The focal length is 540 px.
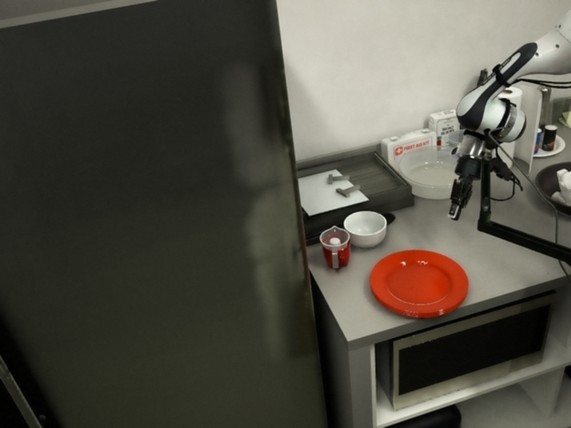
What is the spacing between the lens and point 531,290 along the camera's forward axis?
145.8 cm

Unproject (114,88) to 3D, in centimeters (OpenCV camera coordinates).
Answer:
(-29.8, -21.9, 93.8)

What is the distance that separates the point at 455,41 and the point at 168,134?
131.1 centimetres

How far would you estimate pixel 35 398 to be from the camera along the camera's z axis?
1.228 meters

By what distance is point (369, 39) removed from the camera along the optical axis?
1.823m

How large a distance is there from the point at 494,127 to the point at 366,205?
501 mm

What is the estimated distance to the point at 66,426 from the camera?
130.8 centimetres

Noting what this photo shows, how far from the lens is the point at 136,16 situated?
89.2cm

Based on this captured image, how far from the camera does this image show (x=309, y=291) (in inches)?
51.94

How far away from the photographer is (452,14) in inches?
73.23

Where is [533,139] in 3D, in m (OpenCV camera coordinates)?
(0.876, -0.265, 1.909)

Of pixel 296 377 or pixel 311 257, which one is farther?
pixel 311 257

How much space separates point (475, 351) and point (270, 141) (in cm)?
96.9

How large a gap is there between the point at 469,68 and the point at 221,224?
1.303 m

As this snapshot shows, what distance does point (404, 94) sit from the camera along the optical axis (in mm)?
1969

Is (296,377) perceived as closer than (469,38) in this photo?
Yes

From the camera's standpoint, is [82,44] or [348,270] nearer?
[82,44]
